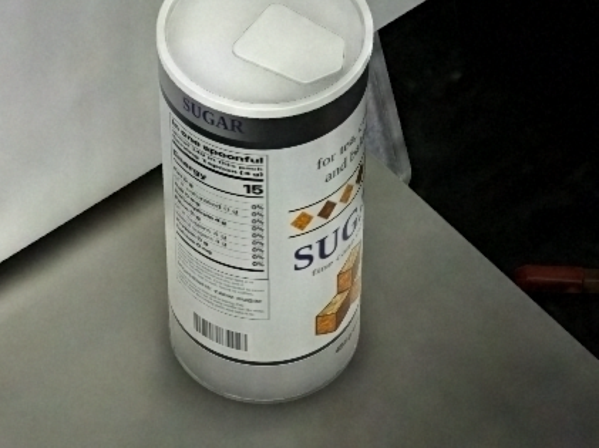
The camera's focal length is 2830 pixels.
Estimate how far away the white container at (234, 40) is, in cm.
105.6
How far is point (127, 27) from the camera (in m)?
1.121
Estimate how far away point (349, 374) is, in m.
1.130
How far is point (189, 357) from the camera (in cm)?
112.3
